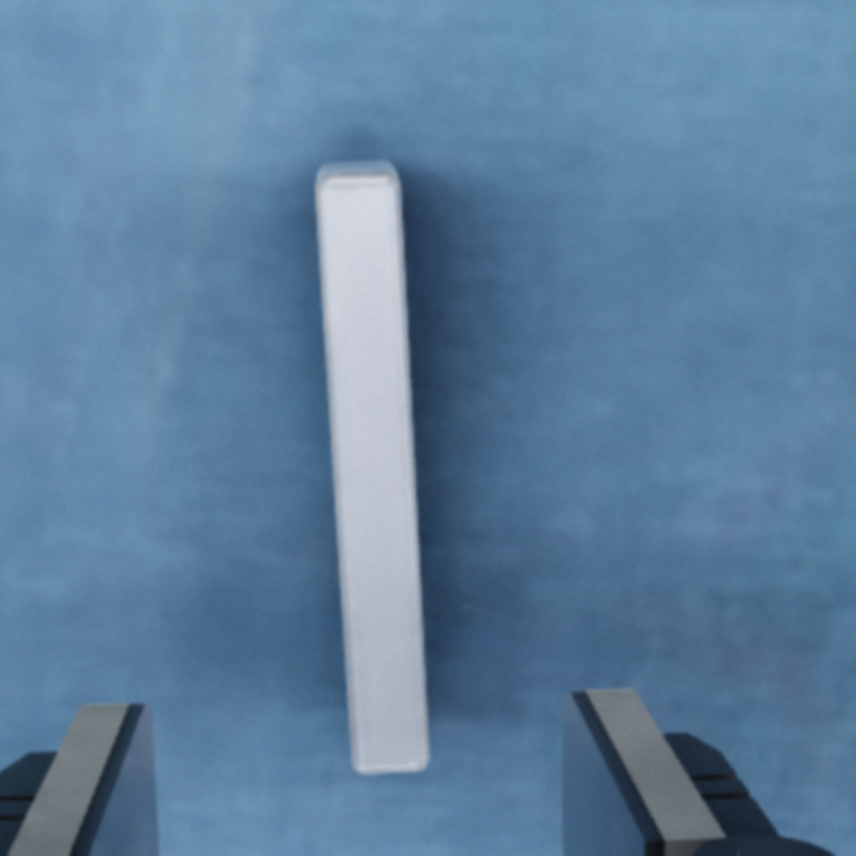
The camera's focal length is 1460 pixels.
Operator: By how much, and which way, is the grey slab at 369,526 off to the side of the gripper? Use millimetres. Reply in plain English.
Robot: To line the gripper up with the grey slab at 369,526, it needs to move 3 mm right.
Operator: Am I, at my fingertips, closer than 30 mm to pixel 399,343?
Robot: Nope
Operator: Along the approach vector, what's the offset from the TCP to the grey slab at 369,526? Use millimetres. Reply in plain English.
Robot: The axial distance from the jaws to the grey slab at 369,526 is 73 mm.
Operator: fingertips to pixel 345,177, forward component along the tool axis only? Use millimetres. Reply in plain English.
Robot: The approach depth from the fingertips to pixel 345,177 is about 70 mm.
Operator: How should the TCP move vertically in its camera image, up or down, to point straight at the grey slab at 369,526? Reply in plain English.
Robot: Judging by the wrist camera, the tool tip reaches alignment with the grey slab at 369,526 by moving up.
